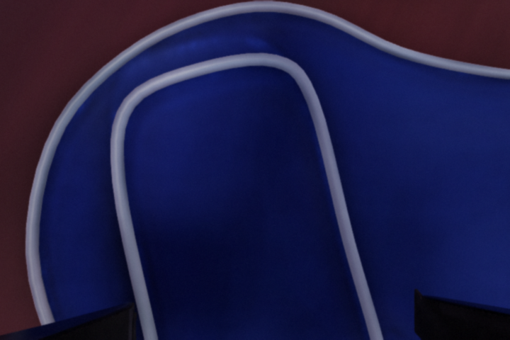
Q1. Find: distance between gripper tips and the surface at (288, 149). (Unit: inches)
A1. The gap is 2.2 inches.

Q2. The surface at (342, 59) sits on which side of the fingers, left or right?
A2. Pretty sure it's right.

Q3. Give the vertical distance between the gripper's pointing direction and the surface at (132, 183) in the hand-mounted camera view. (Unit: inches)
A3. 1.7 inches up in the wrist view.

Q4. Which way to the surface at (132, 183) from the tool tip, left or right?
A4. That's left.

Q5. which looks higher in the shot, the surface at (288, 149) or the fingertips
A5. In the shot, the surface at (288, 149) appears higher than the fingertips.

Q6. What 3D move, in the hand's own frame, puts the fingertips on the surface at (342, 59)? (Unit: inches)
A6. It's 1.3 inches right, 3.8 inches up and 1.1 inches forward.

